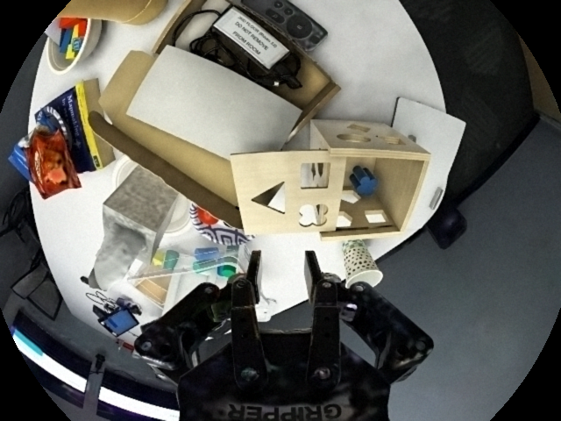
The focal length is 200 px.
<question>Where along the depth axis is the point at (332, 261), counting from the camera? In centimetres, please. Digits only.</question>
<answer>54.6</answer>
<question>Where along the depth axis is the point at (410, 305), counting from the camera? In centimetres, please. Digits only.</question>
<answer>123.3</answer>
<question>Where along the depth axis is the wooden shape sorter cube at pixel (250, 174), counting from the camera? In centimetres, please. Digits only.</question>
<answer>23.4</answer>
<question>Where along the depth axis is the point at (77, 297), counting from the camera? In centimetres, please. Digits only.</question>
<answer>92.8</answer>
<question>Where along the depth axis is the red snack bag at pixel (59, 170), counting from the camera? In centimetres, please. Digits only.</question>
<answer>21.5</answer>
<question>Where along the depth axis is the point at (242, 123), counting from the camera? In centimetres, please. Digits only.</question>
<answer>26.1</answer>
